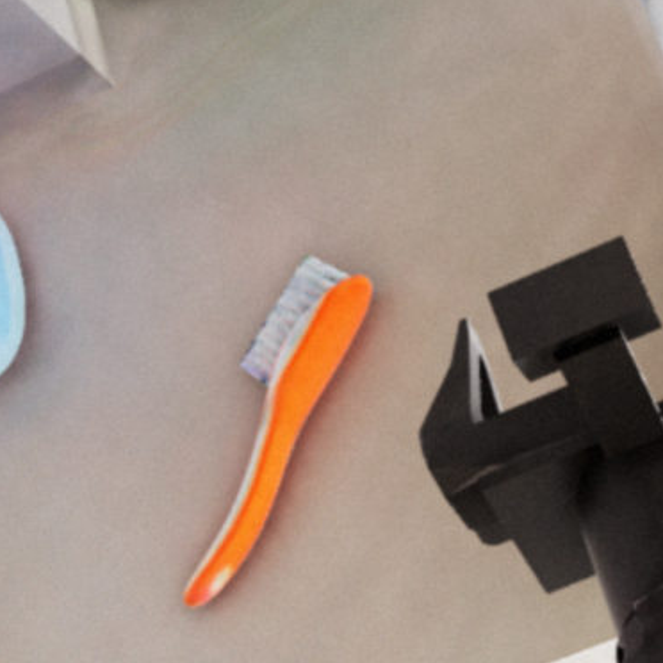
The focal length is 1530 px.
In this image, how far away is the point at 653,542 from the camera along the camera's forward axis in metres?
0.450

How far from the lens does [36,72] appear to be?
935mm

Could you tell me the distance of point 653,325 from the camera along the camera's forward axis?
435 millimetres

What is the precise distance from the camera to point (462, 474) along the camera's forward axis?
19.71 inches

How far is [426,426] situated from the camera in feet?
1.676

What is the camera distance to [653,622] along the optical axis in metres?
0.420

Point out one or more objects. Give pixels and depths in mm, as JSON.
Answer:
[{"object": "orange brush", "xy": [284, 362], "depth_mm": 834}]

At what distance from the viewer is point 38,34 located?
0.901 meters
